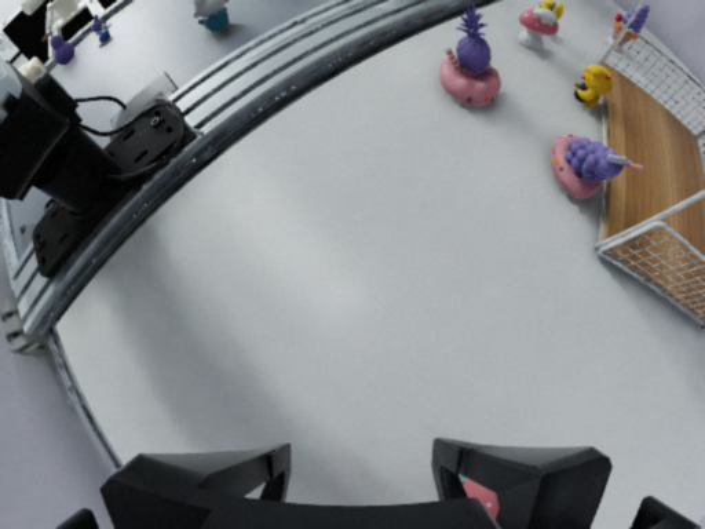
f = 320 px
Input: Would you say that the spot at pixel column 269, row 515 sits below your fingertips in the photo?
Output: Yes
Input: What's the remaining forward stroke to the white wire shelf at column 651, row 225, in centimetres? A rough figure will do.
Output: 3 cm
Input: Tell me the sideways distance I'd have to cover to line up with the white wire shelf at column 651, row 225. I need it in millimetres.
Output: Right by 202 mm
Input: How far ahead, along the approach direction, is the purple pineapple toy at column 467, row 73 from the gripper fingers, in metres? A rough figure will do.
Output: 0.12 m
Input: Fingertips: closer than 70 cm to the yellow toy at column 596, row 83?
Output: Yes
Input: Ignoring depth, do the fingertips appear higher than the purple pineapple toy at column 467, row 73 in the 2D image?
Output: No
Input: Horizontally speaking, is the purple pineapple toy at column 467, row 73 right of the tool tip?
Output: Yes
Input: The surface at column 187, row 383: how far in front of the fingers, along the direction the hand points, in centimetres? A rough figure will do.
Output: 9 cm
